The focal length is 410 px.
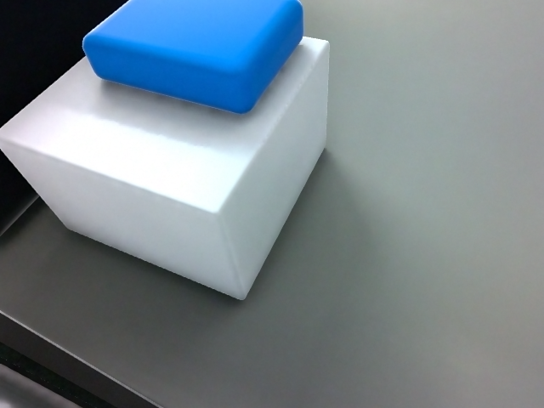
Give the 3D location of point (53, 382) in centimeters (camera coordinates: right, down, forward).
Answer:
(-48.4, 39.5, 91.8)

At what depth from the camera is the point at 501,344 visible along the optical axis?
174 millimetres

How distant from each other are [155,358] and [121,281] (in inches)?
1.76

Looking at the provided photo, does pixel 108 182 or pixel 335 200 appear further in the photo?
pixel 335 200

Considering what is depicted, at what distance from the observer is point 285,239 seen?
0.699 ft

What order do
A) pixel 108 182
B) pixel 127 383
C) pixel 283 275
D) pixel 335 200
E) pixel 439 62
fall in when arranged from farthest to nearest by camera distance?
pixel 439 62
pixel 335 200
pixel 283 275
pixel 127 383
pixel 108 182

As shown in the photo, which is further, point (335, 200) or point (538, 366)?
point (335, 200)

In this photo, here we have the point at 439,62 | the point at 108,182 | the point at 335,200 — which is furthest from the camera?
the point at 439,62

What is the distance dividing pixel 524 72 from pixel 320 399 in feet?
0.826

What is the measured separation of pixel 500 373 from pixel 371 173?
11.5 cm

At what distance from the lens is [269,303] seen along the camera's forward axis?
0.193 meters

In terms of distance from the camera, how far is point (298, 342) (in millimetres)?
180

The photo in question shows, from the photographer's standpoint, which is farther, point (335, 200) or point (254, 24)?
point (335, 200)

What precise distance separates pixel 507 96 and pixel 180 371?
0.828 feet

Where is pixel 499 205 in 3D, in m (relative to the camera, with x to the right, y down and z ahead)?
(0.119, 0.001, 0.216)

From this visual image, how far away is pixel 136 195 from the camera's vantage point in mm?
153

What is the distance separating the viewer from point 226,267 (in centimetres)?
16.8

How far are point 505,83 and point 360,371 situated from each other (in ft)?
0.705

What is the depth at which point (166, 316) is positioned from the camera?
19.2cm

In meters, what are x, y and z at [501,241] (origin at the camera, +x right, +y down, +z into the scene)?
(0.113, 0.019, 0.203)

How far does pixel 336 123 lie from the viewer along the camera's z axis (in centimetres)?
26.2

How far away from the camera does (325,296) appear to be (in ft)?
0.632

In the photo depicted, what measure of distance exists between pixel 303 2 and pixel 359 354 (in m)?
0.299
